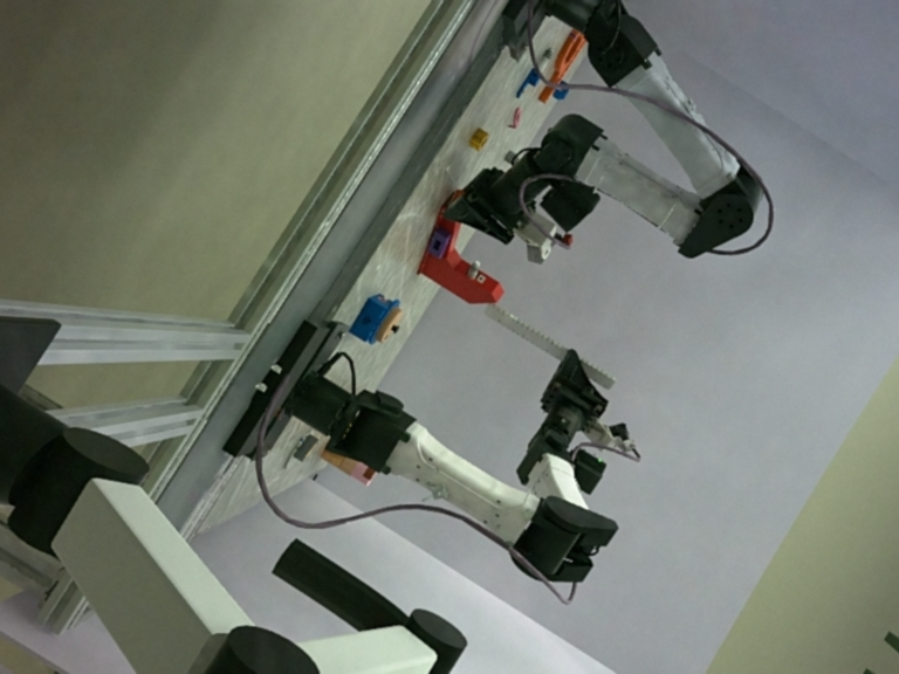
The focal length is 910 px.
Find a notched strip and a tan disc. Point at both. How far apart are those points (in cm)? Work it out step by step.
Notched strip: pixel (491, 313), depth ≈ 160.8 cm
Tan disc: pixel (381, 327), depth ≈ 135.8 cm
Gap across the image ≈ 14.4 cm
Depth gap = 160.8 − 135.8 = 25.0 cm
Total distance = √(gap across the image² + depth gap²) = √(14.4² + 25.0²) = 28.9 cm
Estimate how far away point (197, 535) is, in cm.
127.6
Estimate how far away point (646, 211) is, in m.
1.28
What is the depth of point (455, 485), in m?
1.16
